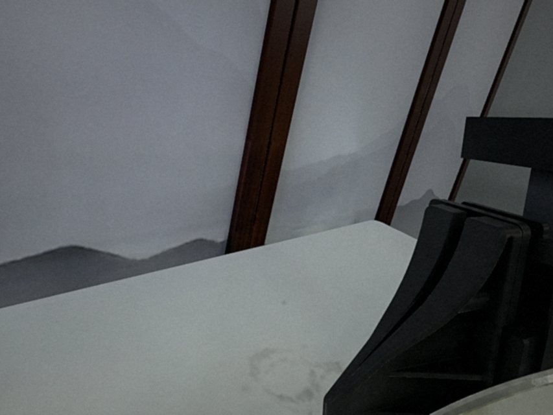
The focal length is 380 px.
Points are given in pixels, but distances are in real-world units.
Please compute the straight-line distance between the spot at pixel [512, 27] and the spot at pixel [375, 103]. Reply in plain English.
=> Just about 73.4 cm.
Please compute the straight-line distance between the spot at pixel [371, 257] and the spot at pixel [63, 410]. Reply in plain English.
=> Just about 51.6 cm.
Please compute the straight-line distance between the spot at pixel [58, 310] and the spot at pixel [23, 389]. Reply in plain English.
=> Just about 10.2 cm.
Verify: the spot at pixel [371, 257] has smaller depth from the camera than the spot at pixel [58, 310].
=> No
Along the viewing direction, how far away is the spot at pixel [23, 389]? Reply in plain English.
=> The spot at pixel [23, 389] sits about 31.1 cm away.
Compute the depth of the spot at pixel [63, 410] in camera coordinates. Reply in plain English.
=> I'd say 30.1 cm.
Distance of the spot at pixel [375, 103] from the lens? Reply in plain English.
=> The depth is 83.6 cm.
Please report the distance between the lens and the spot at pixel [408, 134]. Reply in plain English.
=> Around 96.9 cm.
